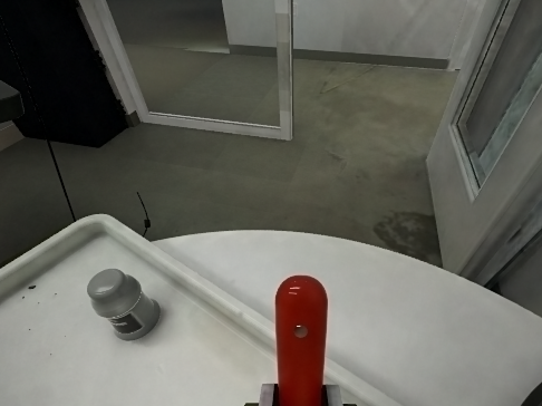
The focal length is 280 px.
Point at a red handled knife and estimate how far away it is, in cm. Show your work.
Location: (308, 302)
Edges: (277, 375), (323, 375)
Apparent size = 323 - 277 = 46 px
True size: about 1.6 cm
Depth = focal length * true size / apparent size = 280 * 1.6 / 46 = 9.7 cm
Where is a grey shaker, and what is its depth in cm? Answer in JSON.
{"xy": [108, 292], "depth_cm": 22.7}
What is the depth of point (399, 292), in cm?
30.8
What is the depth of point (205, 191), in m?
1.539
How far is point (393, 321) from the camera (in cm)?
28.5
